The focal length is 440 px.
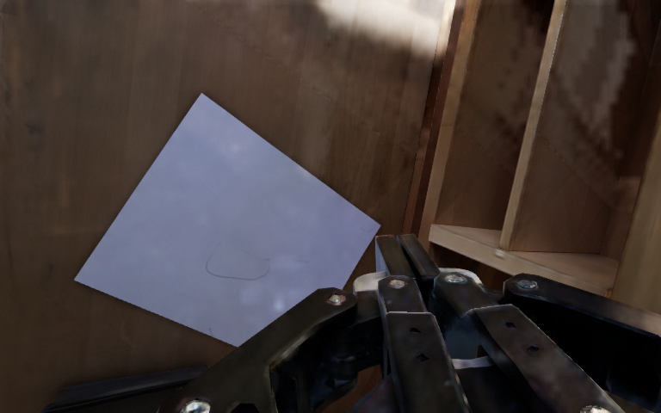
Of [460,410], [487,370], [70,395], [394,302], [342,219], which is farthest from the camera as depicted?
[342,219]

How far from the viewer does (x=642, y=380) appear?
0.108 m

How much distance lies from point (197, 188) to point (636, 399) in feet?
1.354

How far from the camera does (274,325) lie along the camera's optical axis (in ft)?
0.358

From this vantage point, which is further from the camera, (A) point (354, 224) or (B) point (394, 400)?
(A) point (354, 224)

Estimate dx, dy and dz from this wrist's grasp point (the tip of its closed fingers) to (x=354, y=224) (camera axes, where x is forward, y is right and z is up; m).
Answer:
(0.387, 0.005, -0.003)

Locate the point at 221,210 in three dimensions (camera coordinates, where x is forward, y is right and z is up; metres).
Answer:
(0.472, -0.117, -0.004)

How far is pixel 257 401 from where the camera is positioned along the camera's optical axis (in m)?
0.084

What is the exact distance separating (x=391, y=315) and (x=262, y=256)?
416 millimetres

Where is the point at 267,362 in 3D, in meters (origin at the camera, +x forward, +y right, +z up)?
(0.096, -0.014, -0.034)

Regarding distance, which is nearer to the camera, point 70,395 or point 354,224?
point 70,395

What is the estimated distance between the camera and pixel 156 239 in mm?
445

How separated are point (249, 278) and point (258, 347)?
41.3 centimetres

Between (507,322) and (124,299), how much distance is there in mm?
428

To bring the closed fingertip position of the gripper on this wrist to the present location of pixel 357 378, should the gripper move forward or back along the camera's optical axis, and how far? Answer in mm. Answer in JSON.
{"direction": "back", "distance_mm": 48}

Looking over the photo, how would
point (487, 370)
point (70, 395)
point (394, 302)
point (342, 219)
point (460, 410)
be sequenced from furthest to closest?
point (342, 219) → point (70, 395) → point (394, 302) → point (487, 370) → point (460, 410)

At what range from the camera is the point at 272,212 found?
0.501 metres

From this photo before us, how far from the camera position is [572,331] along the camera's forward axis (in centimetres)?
11.8

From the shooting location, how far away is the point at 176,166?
441 mm

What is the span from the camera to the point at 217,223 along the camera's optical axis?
0.472 metres

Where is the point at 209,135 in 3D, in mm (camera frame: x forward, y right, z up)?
(449, -123, 72)

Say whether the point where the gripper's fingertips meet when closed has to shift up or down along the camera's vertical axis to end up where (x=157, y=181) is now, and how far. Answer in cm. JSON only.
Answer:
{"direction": "up", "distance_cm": 4.5}

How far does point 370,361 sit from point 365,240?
451 millimetres

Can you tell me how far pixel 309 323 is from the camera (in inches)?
4.32

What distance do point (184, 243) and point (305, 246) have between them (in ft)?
0.466

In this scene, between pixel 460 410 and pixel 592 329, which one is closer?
pixel 460 410

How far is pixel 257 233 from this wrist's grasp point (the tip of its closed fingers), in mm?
343
